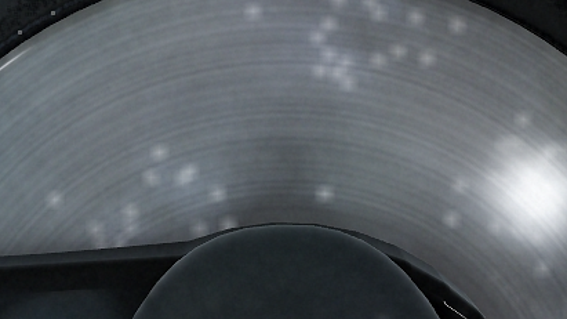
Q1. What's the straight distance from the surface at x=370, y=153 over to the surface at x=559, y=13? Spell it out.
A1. Forty-nine millimetres

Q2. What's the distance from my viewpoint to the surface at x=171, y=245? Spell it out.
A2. One hundred eight millimetres

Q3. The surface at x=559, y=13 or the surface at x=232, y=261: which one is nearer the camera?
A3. The surface at x=232, y=261

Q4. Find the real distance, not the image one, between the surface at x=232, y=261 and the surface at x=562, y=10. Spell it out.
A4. Eighty-nine millimetres

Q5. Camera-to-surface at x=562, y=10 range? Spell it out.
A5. One hundred thirteen millimetres

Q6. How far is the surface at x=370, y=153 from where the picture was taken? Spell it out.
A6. One hundred eight millimetres

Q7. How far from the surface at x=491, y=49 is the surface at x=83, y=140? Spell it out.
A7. Eighty-four millimetres

